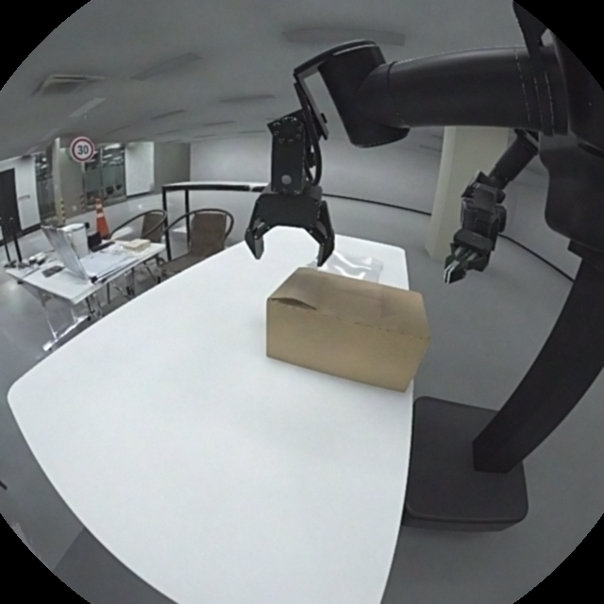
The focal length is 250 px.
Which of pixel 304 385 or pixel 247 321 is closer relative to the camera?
pixel 304 385

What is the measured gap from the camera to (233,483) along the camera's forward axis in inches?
8.16

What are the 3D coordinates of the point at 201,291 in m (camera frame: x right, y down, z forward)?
(-0.232, -0.025, 0.555)

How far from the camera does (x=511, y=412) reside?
0.574 metres

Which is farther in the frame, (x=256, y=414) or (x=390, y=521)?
(x=256, y=414)

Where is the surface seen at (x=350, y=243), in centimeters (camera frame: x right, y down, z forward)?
(19.9, -24.2, 100.8)

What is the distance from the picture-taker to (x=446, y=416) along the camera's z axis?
0.885m

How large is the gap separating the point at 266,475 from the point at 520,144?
38.31 inches

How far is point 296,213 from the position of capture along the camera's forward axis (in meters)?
0.315

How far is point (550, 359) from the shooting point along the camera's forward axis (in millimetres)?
460

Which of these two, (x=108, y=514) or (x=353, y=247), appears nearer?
(x=108, y=514)

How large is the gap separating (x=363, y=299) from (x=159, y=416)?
32.4cm

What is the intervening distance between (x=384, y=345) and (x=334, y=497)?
192 millimetres

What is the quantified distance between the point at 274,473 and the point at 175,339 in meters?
0.283

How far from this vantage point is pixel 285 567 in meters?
0.134

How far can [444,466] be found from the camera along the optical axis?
2.236ft

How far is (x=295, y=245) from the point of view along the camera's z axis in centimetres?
90.5
